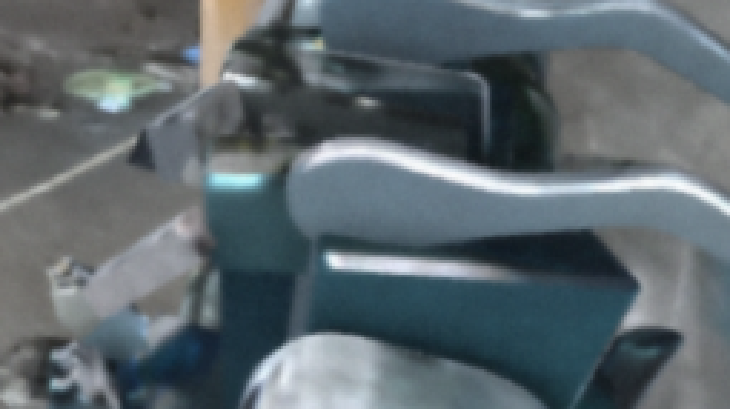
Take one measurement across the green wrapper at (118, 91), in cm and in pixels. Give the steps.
Physical size: about 14.7 cm
Edges: (65, 91), (171, 91)
Size in the image = 171 - 65 = 106 px
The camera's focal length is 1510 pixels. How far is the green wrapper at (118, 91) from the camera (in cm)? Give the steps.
Distance from the camera = focal length * physical size / size in the image = 1510 * 14.7 / 106 = 209.4 cm
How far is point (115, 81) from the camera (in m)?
2.088
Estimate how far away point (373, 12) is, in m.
0.367
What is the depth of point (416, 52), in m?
0.372
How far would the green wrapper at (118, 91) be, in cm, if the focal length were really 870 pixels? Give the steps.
Distance from the camera = focal length * physical size / size in the image = 870 * 14.7 / 106 = 120.7 cm
